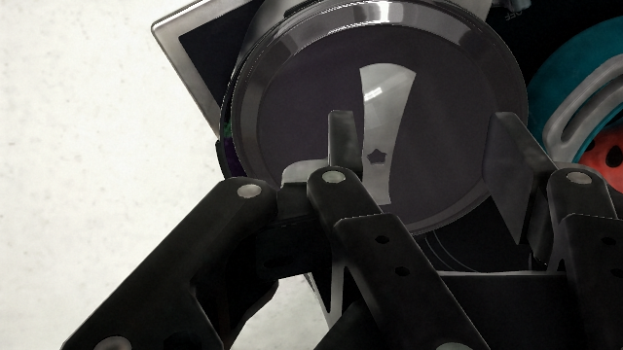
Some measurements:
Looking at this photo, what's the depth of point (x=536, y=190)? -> 13.8 centimeters
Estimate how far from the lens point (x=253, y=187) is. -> 12.3 centimeters
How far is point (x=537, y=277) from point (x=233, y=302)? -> 6.2 centimeters
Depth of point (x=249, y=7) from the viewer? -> 28.3 centimeters
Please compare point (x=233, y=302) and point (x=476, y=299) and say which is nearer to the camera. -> Point (x=476, y=299)
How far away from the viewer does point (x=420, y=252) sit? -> 9.7 centimeters
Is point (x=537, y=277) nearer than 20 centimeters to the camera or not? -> Yes
